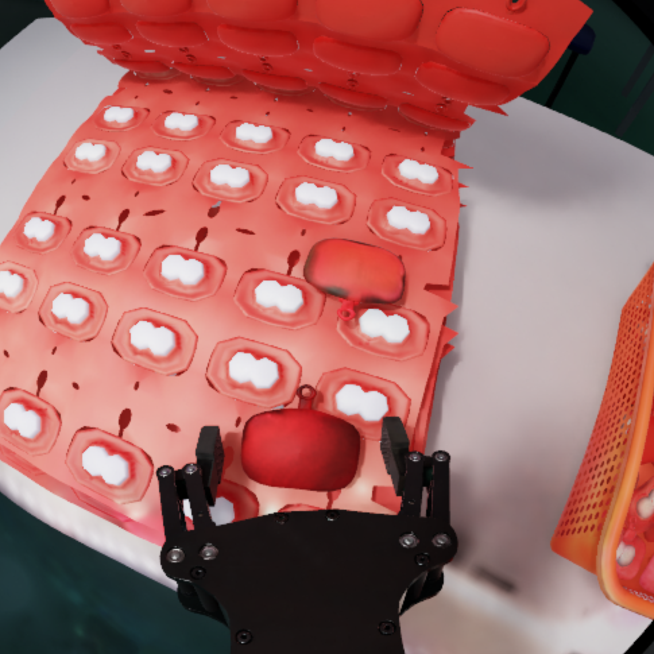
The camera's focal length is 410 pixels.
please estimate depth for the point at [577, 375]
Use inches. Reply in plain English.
In this image, the depth of the point at [577, 375] is roughly 11.2 inches.

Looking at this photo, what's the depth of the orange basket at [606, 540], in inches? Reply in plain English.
The camera is separated from the orange basket at [606, 540] by 6.0 inches.

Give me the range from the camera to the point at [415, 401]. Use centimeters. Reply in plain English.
The estimated depth of the point at [415, 401] from the camera is 20.1 centimeters.

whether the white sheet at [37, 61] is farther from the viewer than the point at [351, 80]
yes

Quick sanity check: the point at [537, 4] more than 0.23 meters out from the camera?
no

